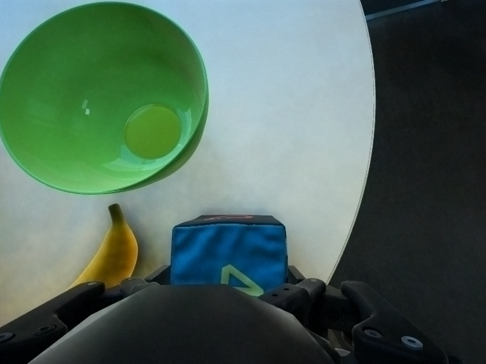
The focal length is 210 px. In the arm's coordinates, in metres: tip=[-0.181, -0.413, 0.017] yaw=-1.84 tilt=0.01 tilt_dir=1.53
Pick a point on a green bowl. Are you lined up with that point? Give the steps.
Green bowl: pixel (131, 132)
Where the gripper would land: (233, 260)
Error right in the image ≈ -0.115 m
Error up in the image ≈ 0.138 m
Image right, in the arm's axes = (cos(yaw), sin(yaw)) = (cos(-1.84), sin(-1.84)) = (-0.266, -0.964)
Image up, in the arm's axes = (-sin(yaw), cos(yaw)) = (0.964, -0.266)
Move = error right · image right + error up · image up = -0.115 · (-0.266, -0.964) + 0.138 · (0.964, -0.266) = (0.164, 0.074) m
Target = tip + move = (-0.181, -0.413) + (0.164, 0.074) = (-0.017, -0.339) m
Distance to move = √(0.164² + 0.074²) = 0.180 m
Lined up (within 0.02 m)? 0.180 ≥ 0.02, so no
